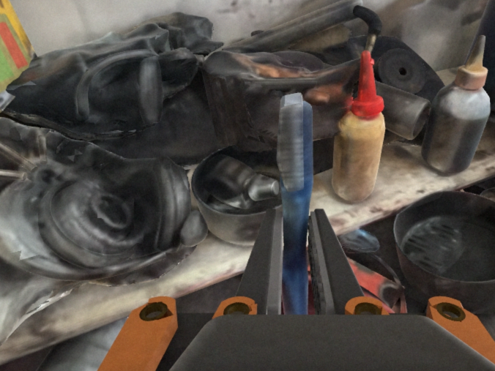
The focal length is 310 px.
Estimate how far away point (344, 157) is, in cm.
24.7
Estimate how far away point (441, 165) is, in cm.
29.2
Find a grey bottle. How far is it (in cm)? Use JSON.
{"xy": [465, 113], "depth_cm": 25.9}
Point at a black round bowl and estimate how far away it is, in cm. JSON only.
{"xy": [474, 242], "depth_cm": 27.4}
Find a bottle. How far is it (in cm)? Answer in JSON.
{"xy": [355, 181], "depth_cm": 25.7}
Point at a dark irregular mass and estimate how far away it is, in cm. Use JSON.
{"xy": [94, 92], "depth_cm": 24.2}
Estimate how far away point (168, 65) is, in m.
0.251
